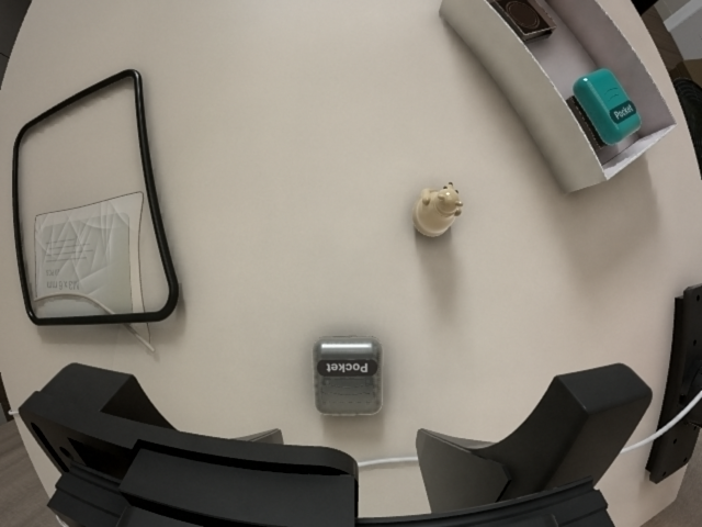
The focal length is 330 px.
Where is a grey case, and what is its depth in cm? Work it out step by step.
Location: (348, 358)
Endpoints: (312, 375), (382, 375)
Size in the image = 382 − 312 = 70 px
Real size ≈ 3.9 cm
Depth = focal length × real size ÷ size in the image = 330 × 3.9 ÷ 70 = 18.4 cm
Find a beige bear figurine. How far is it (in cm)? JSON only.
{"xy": [443, 212], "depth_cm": 15.6}
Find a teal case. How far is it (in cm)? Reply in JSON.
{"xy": [616, 119], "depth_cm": 14.7}
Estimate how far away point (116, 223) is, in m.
0.20
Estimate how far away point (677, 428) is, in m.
0.17
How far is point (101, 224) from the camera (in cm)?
19.5
